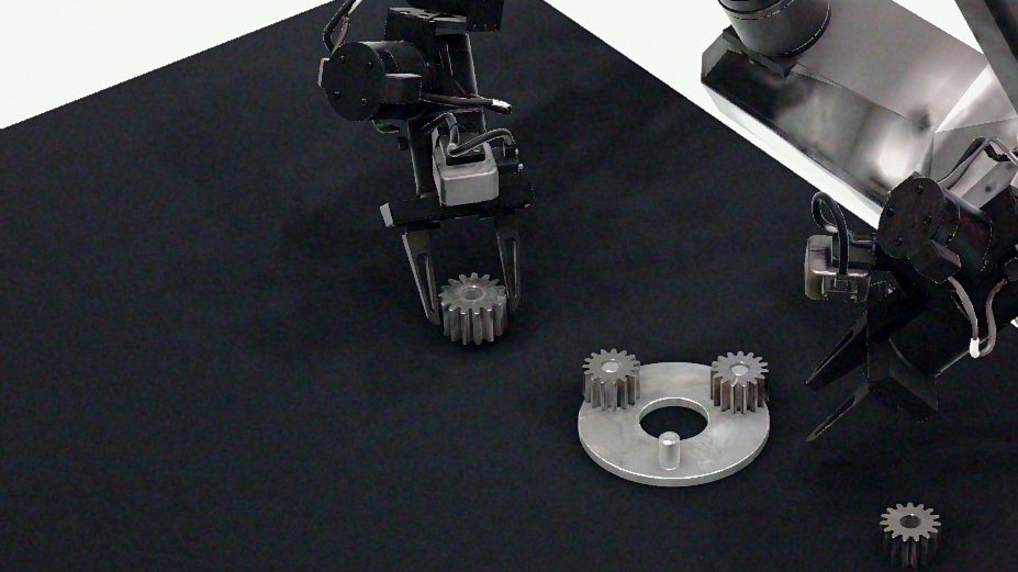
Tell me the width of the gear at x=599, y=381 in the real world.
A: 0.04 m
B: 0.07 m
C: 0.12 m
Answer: A: 0.04 m
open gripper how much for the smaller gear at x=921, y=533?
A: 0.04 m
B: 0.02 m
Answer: A: 0.04 m
